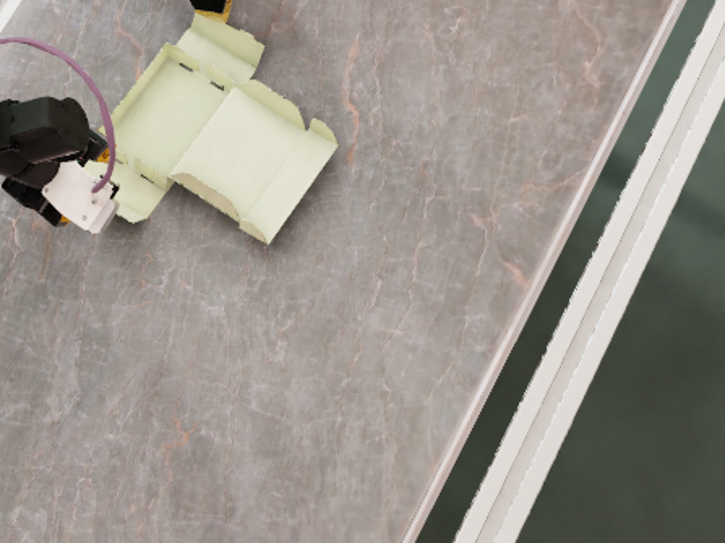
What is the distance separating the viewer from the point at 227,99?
201.9 cm

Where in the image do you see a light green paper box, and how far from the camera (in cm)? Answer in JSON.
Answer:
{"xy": [258, 169], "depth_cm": 199.8}

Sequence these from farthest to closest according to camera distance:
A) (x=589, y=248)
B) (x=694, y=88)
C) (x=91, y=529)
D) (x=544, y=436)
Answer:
1. (x=589, y=248)
2. (x=91, y=529)
3. (x=694, y=88)
4. (x=544, y=436)

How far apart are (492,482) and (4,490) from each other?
1023 millimetres

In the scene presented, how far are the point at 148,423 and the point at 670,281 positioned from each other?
119.9 centimetres

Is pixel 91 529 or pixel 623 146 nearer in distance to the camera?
pixel 91 529

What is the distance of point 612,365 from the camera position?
2.81m

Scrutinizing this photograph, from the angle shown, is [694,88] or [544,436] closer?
[544,436]

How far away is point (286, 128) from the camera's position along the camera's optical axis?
2016mm

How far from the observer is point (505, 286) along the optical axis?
2.01 meters

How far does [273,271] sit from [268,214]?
2.63 inches

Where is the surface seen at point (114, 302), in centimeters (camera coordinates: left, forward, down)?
(28.2, 197.0, 3.6)

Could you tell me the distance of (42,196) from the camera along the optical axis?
1848 millimetres

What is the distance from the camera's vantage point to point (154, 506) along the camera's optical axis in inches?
74.69

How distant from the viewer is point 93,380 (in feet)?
6.36

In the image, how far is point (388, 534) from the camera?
75.09 inches

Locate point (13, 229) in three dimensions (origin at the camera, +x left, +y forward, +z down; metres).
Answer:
(0.403, 1.991, -0.048)

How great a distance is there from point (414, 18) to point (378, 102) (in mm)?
122
